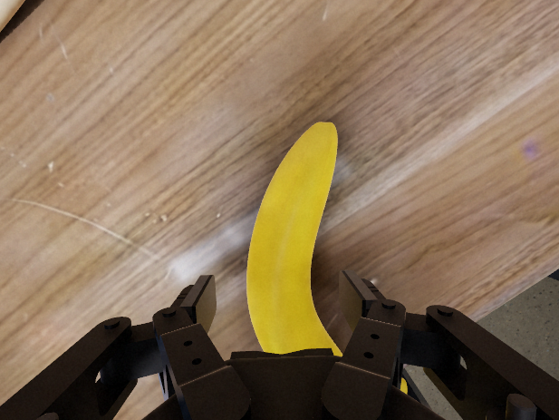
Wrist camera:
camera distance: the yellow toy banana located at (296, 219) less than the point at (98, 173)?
yes
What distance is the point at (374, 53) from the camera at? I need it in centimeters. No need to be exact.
Its depth is about 16 cm.
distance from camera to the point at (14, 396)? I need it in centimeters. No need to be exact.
Close to 7 cm.
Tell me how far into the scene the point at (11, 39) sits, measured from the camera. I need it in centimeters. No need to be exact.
Approximately 16 cm.
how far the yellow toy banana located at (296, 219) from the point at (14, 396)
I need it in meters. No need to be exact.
Around 0.11 m, point to point.
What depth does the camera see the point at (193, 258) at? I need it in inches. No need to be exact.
The camera is 7 in from the point at (193, 258).
